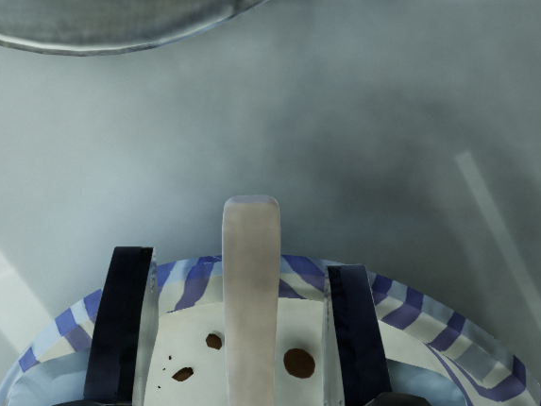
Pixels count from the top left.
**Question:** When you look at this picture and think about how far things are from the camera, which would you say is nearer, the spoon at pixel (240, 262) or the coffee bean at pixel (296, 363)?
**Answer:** The spoon.

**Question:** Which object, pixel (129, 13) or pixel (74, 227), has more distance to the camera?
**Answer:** Pixel (74, 227).

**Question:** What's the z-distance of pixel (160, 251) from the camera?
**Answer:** 21.7 cm.

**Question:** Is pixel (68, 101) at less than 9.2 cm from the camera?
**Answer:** No.

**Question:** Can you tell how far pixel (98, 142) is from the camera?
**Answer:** 20.4 cm.

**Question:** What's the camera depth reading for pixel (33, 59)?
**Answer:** 19.6 cm.

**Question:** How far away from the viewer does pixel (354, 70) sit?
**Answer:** 19.8 cm.

